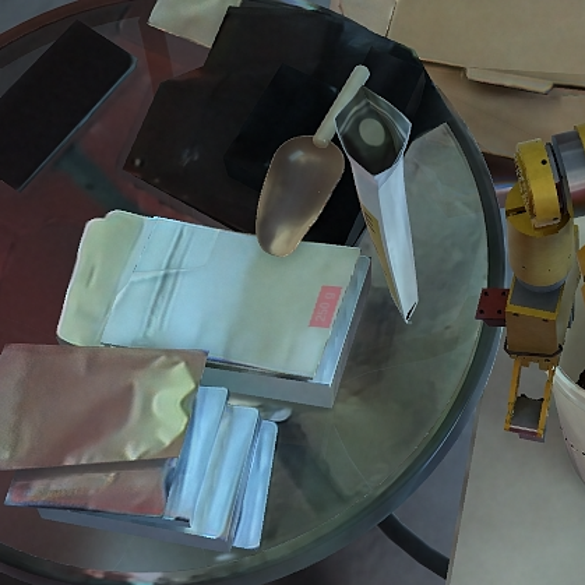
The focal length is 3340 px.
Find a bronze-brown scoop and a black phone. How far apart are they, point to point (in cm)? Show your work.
Bronze-brown scoop: pixel (307, 159), depth: about 286.9 cm
Black phone: pixel (59, 108), depth: about 296.9 cm
Offset in the image plane: about 23.1 cm
Depth offset = 296.9 - 286.9 = 10.0 cm
Distance = sqrt(offset in the image plane^2 + depth offset^2) = sqrt(23.1^2 + 10.0^2) = 25.2 cm
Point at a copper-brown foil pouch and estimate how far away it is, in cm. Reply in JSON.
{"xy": [49, 430], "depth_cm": 277.1}
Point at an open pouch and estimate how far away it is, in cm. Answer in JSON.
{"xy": [379, 120], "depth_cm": 274.4}
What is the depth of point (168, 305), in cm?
282.8
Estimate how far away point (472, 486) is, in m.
3.122
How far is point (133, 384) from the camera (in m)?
2.778
